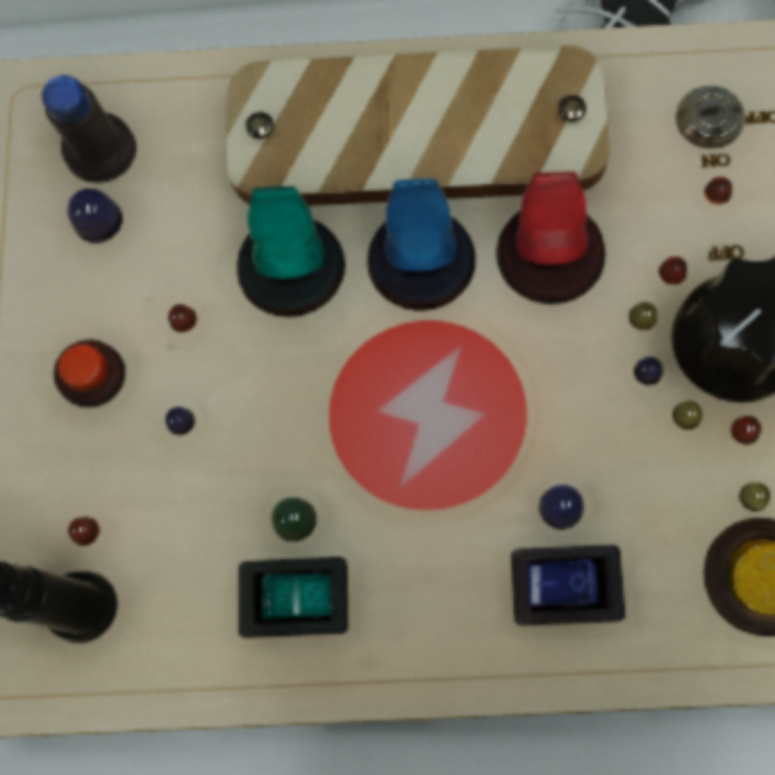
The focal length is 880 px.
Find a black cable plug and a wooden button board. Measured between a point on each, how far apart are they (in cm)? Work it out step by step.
Black cable plug: pixel (82, 601), depth ≈ 16.3 cm
Wooden button board: pixel (357, 298), depth ≈ 18.4 cm
Offset in the image plane ≈ 7.9 cm
Depth offset = 18.4 - 16.3 = 2.1 cm
Distance = sqrt(offset in the image plane^2 + depth offset^2) = sqrt(7.9^2 + 2.1^2) = 8.2 cm
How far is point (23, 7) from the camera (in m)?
0.227
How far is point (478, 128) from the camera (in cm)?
18.6
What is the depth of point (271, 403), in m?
0.180
